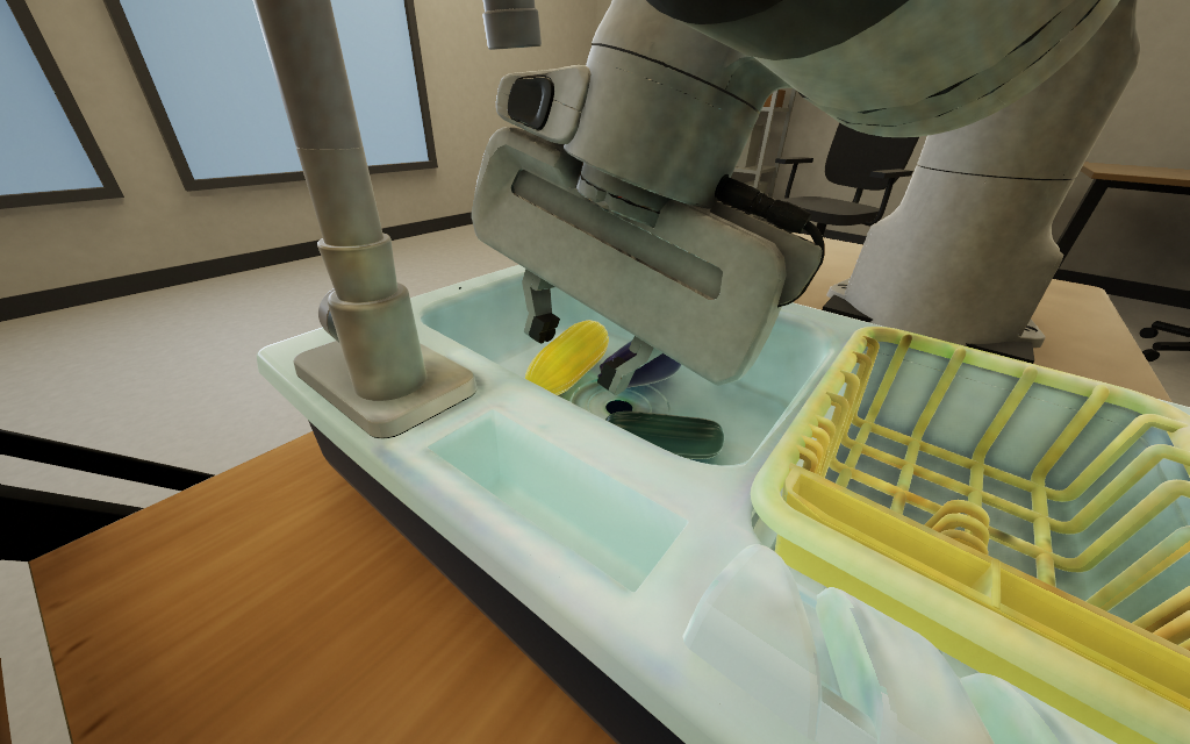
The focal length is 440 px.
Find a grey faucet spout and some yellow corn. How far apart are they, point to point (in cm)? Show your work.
Grey faucet spout: at (322, 112), depth ≈ 12.8 cm
Yellow corn: at (560, 362), depth ≈ 27.9 cm
Offset across the image ≈ 9.1 cm
Depth offset = 27.9 - 12.8 = 15.1 cm
Distance = √(offset across the image² + depth offset²) = √(9.1² + 15.1²) = 17.6 cm
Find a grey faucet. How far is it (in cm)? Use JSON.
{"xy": [442, 384], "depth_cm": 18.7}
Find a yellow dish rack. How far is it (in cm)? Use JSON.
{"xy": [869, 544], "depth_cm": 12.6}
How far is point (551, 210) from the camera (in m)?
0.257
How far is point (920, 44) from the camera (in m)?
0.108
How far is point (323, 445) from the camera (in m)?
0.235
